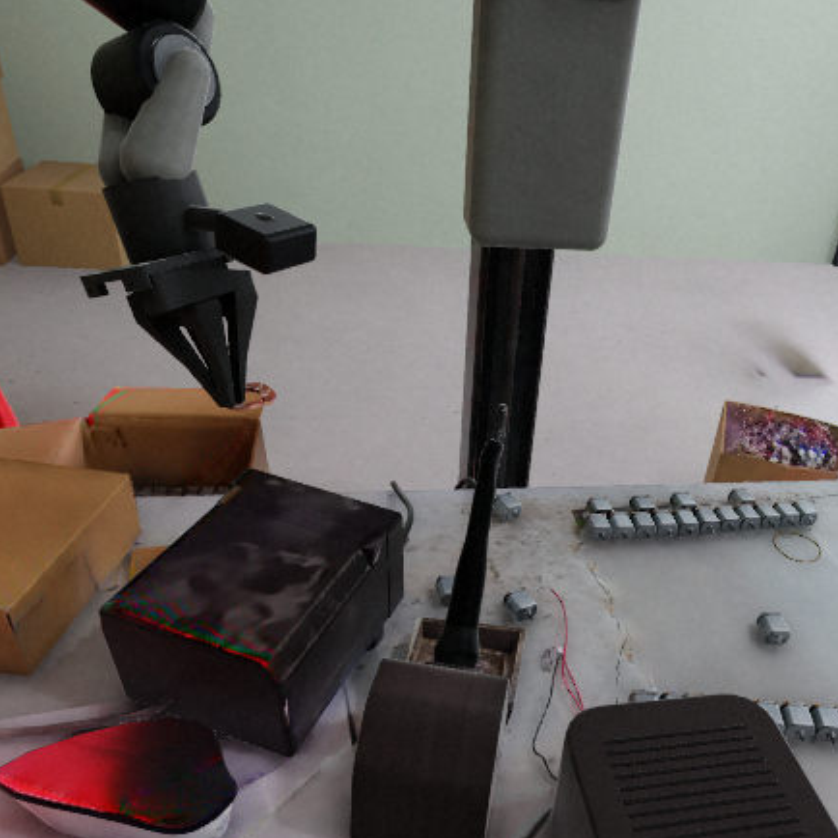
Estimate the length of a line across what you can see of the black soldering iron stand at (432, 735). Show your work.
Actual size: about 6.9 cm
Edge pixels: (361, 722), (501, 748)
Size in the image = sqrt((501 - 361)^2 + (748 - 722)^2) = 142 px
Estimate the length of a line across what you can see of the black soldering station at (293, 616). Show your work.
Actual size: about 14.4 cm
Edge pixels: (150, 563), (374, 646)
Size in the image = sqrt((374 - 150)^2 + (646 - 563)^2) = 239 px
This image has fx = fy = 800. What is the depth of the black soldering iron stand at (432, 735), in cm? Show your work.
Distance from the camera = focal length * actual size / size in the image = 800 * 6.9 / 142 = 38.9 cm
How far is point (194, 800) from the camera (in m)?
0.389
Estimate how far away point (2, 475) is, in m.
0.563
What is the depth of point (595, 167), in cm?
90.0
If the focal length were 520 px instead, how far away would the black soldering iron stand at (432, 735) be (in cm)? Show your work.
Distance from the camera = focal length * actual size / size in the image = 520 * 6.9 / 142 = 25.3 cm
